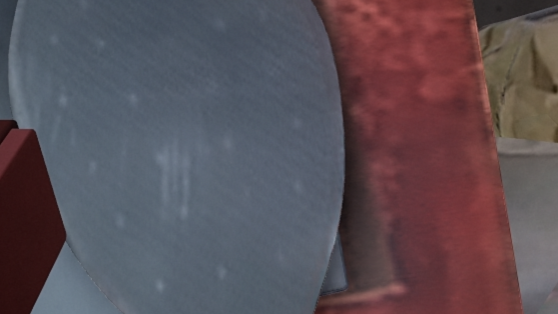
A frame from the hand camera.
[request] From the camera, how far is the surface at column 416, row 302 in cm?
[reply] 27.4 centimetres.
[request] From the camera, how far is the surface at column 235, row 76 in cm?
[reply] 27.5 centimetres.
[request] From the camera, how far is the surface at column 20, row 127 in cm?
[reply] 27.9 centimetres.
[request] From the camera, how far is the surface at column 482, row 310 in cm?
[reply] 27.1 centimetres.
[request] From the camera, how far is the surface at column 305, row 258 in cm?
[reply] 25.7 centimetres.
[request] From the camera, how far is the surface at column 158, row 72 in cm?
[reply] 27.9 centimetres.
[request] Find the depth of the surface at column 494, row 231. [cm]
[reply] 27.7 centimetres.
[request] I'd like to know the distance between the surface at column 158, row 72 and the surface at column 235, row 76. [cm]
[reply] 2.9 centimetres.
